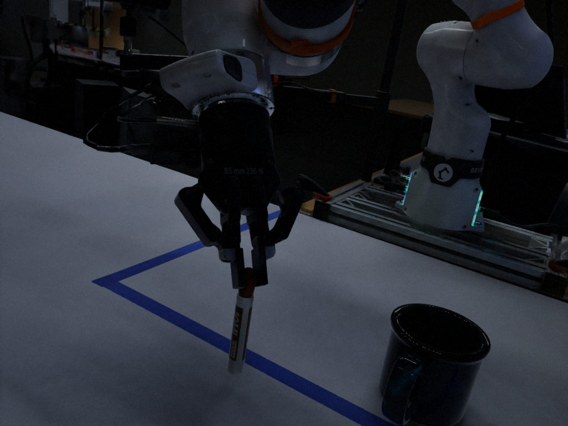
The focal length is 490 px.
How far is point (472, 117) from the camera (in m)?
0.91
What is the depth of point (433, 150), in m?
0.96
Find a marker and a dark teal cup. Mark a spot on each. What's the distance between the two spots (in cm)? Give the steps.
Marker: at (241, 335), depth ≈ 49.3 cm
Dark teal cup: at (418, 356), depth ≈ 48.8 cm
Offset across the image ≈ 18.0 cm
Depth offset = 49.3 − 48.8 = 0.5 cm
Total distance = √(offset across the image² + depth offset²) = √(18.0² + 0.5²) = 18.0 cm
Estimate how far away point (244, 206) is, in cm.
47.9
